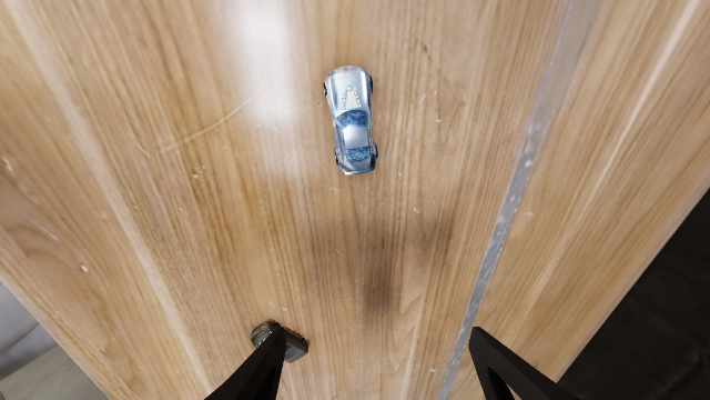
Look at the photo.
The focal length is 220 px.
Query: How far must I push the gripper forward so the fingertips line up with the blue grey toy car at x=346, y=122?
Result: 8.4 cm
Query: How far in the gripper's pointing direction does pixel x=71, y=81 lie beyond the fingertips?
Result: 7.5 cm
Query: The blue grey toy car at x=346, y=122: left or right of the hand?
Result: left
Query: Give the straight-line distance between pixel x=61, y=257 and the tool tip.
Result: 26.9 cm
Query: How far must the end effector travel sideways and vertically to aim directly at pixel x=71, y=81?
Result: 18.7 cm left, then 12.1 cm up
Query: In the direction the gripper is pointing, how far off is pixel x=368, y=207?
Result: 11.4 cm
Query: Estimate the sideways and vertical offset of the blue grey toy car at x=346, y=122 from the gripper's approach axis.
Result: 1.7 cm left, then 9.7 cm up
